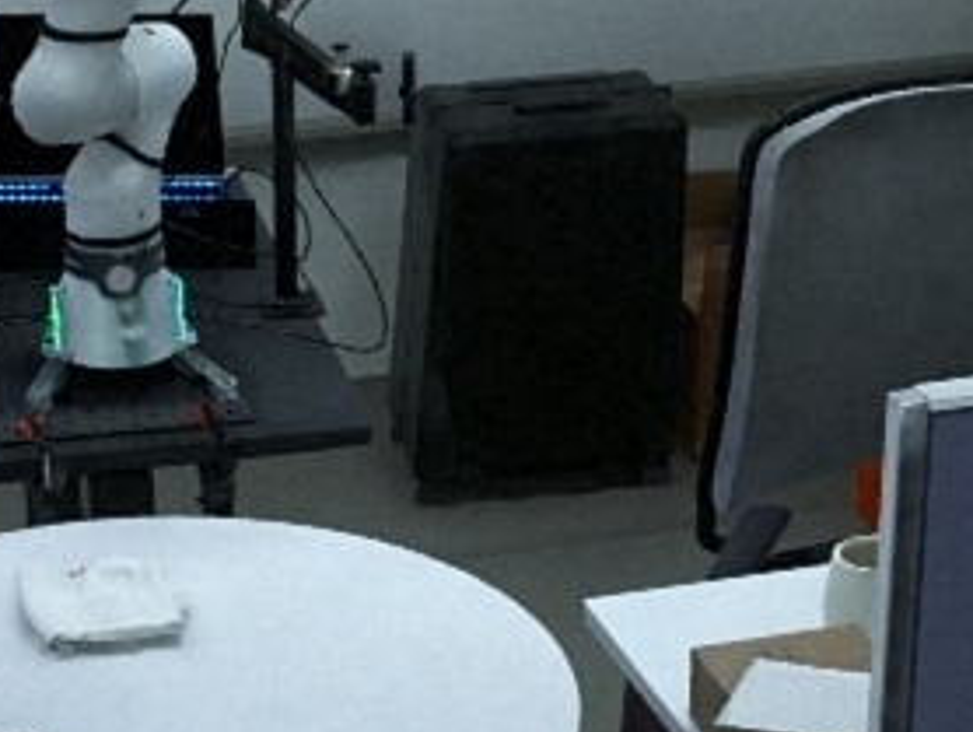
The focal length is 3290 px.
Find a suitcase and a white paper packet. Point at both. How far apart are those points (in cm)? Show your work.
Suitcase: at (547, 173), depth: about 540.6 cm
White paper packet: at (799, 709), depth: about 320.0 cm
Gap across the image: about 79.3 cm
Depth gap = 540.6 - 320.0 = 220.6 cm
Distance = sqrt(gap across the image^2 + depth gap^2) = sqrt(79.3^2 + 220.6^2) = 234.4 cm
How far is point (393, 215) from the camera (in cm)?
599.1
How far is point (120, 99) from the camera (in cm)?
379.9
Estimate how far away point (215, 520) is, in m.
3.82
